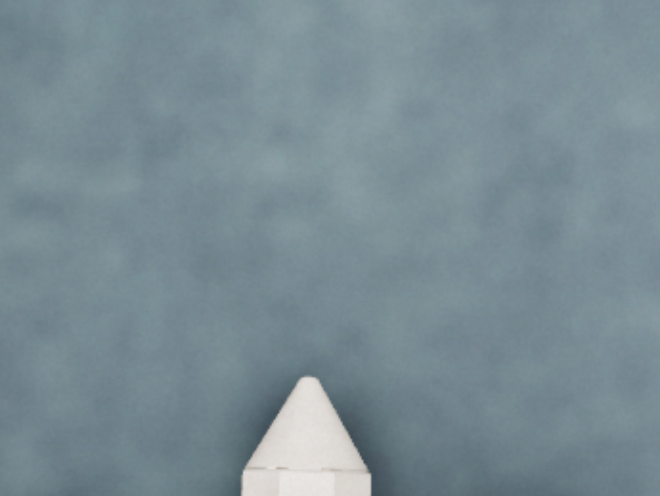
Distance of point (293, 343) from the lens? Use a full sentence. The estimated depth of point (293, 343) from the camera is 16.5 cm.
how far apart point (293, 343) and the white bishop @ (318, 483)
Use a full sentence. The Euclidean distance from point (293, 343) to the white bishop @ (318, 483) measures 2.4 cm.
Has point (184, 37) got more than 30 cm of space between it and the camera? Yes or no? No
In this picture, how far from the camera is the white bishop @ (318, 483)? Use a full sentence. The camera is separated from the white bishop @ (318, 483) by 14.7 cm.
